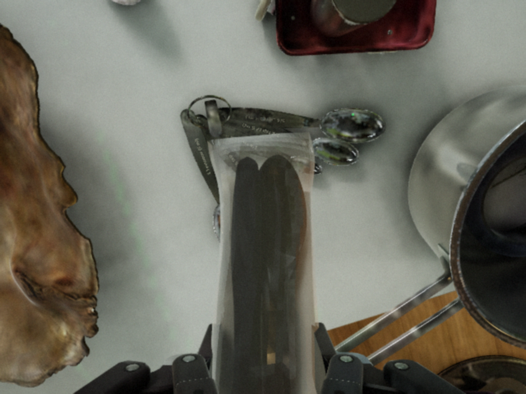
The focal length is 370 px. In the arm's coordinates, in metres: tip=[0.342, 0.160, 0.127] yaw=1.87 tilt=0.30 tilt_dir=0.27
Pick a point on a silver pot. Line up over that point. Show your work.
Silver pot: pixel (438, 208)
Going straight down, the gripper lands at: (266, 221)
Error right in the picture ~ 0.113 m
Error up in the picture ~ 0.041 m
Picture right, in the arm's axes = (cos(yaw), sin(yaw)) = (cos(1.87), sin(1.87)) = (-0.295, 0.956)
Picture up, in the arm's axes = (-sin(yaw), cos(yaw)) = (-0.956, -0.295)
Move = error right * picture right + error up * picture up = 0.113 * (-0.295, 0.956) + 0.041 * (-0.956, -0.295) = (-0.073, 0.096) m
New position = tip + move = (0.342, 0.160) + (-0.073, 0.096) = (0.269, 0.256) m
Length of the move = sqrt((-0.073)**2 + 0.096**2) = 0.121 m
Already lined up (within 0.02 m)? 0.121 >= 0.02, so no
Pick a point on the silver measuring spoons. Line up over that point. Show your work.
Silver measuring spoons: pixel (368, 123)
Going straight down, the gripper lands at: (266, 221)
Error right in the picture ~ 0.080 m
Error up in the picture ~ 0.085 m
Picture right, in the arm's axes = (cos(yaw), sin(yaw)) = (cos(1.87), sin(1.87)) = (-0.295, 0.956)
Picture up, in the arm's axes = (-sin(yaw), cos(yaw)) = (-0.956, -0.295)
Move = error right * picture right + error up * picture up = 0.080 * (-0.295, 0.956) + 0.085 * (-0.956, -0.295) = (-0.105, 0.051) m
New position = tip + move = (0.342, 0.160) + (-0.105, 0.051) = (0.237, 0.211) m
Length of the move = sqrt((-0.105)**2 + 0.051**2) = 0.117 m
Already lined up (within 0.02 m)? 0.117 >= 0.02, so no
